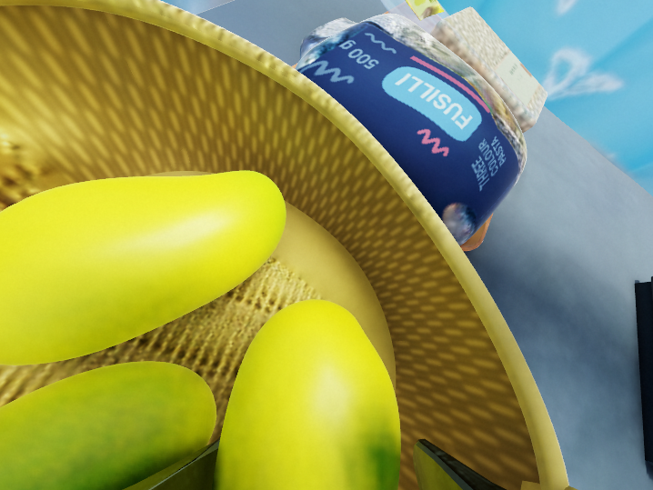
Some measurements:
Query: i need the depth for the spot at 507,162
Tell me briefly.
Result: Along the camera's viewing axis, the spot at 507,162 is 154 millimetres out.
Query: What distance separates the yellow mango at 75,305 from the camera? Tell me briefly.
Result: Seen from the camera, the yellow mango at 75,305 lies at a depth of 69 millimetres.
Query: What's the range from the camera to the spot at 148,229? Tell me briefly.
Result: The distance from the camera to the spot at 148,229 is 77 millimetres.
